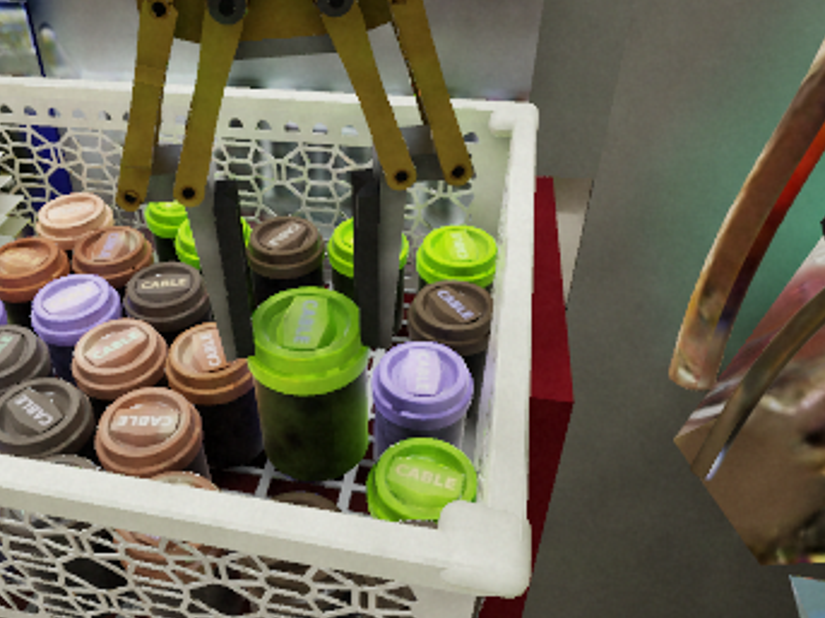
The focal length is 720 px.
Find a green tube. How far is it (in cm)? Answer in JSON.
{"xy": [304, 373], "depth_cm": 27.2}
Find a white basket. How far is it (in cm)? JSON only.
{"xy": [441, 563], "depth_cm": 21.0}
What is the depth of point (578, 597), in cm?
111.7
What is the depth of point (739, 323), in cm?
79.5
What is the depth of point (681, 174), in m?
0.717
